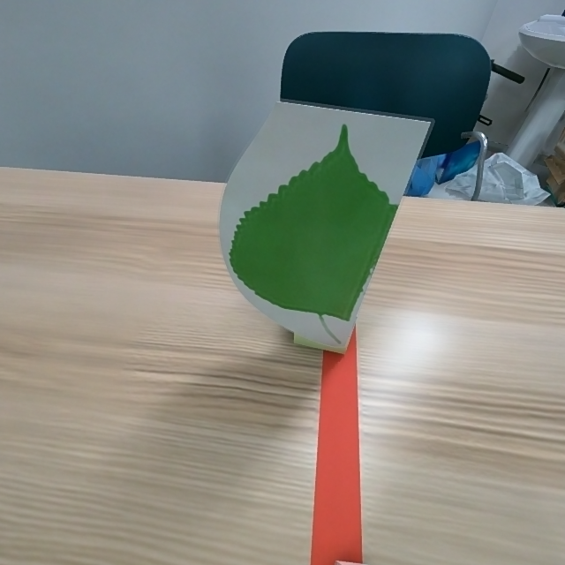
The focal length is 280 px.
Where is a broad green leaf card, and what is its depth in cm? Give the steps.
Pixel: (311, 209)
Endpoints: (226, 177), (388, 240)
Size in pixels = √((388 − 226)² + (240 − 177)²) = 174 px
Real size ≈ 6.0 cm
Distance = focal length × real size ÷ size in pixels = 280 × 6.0 ÷ 174 = 9.7 cm
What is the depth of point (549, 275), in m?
0.217
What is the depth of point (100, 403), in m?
0.151
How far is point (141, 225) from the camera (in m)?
0.259
